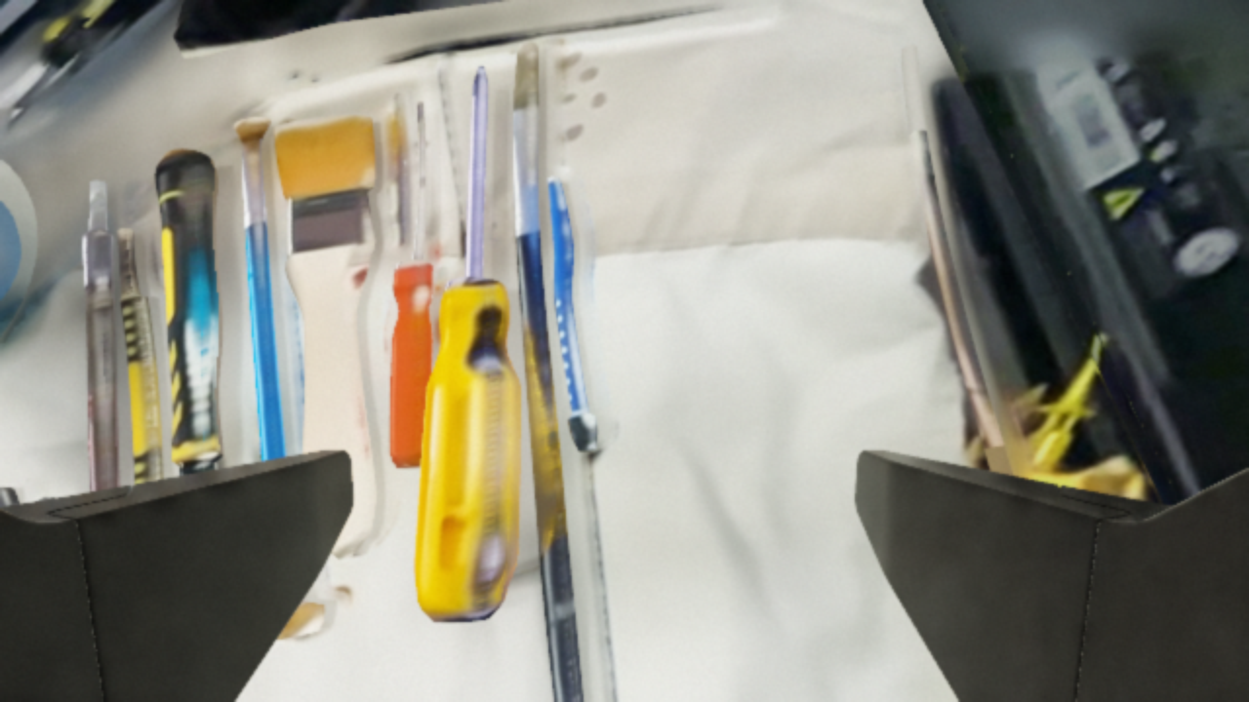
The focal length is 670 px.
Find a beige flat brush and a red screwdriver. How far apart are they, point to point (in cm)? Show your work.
Beige flat brush: at (336, 250), depth: about 21.9 cm
Red screwdriver: at (414, 357), depth: about 20.5 cm
Offset in the image plane: about 4.6 cm
Depth offset = 21.9 - 20.5 = 1.4 cm
Total distance = sqrt(offset in the image plane^2 + depth offset^2) = sqrt(4.6^2 + 1.4^2) = 4.8 cm
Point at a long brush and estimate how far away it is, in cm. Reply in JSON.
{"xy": [549, 502], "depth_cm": 19.6}
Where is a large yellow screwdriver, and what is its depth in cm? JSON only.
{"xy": [479, 457], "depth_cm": 18.4}
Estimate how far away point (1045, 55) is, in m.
0.234
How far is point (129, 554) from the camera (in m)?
0.069
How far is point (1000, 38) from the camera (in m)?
0.237
